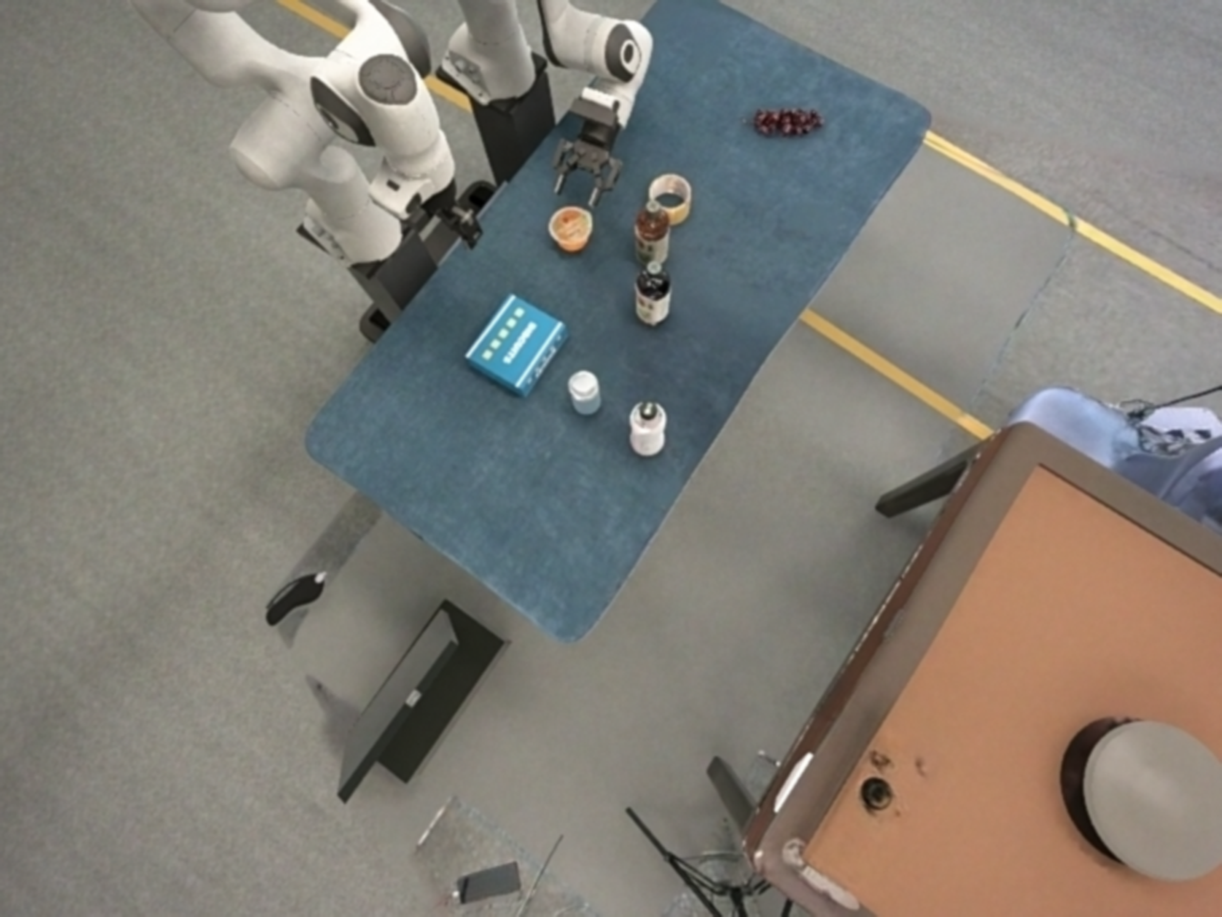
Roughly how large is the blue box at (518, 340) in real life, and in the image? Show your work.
Real size ≈ 16.9 cm
Edge pixels: (493, 378), (540, 310)
Apparent size = √((540 − 493)² + (378 − 310)²) = 83 px
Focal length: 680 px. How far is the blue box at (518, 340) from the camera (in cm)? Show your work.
Distance = focal length × real size / apparent size = 680 × 16.9 / 83 = 138.5 cm
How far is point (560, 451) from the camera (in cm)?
136.8
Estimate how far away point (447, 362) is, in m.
1.426
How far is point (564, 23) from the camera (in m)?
1.257
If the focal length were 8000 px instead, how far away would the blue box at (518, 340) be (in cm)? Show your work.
Distance = focal length × real size / apparent size = 8000 × 16.9 / 83 = 1628.9 cm
